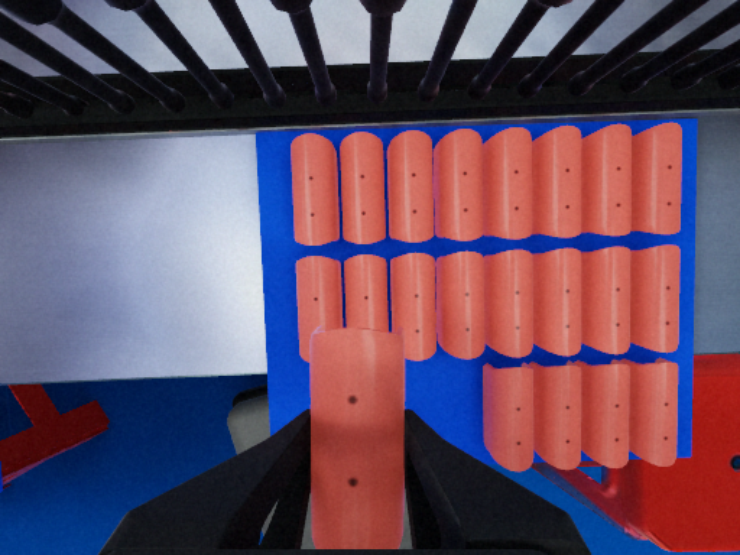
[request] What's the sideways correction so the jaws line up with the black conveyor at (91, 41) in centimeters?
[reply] Left by 14.6 cm
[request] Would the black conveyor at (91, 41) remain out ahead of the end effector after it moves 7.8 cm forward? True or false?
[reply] True
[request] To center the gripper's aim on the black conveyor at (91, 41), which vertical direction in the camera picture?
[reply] Up
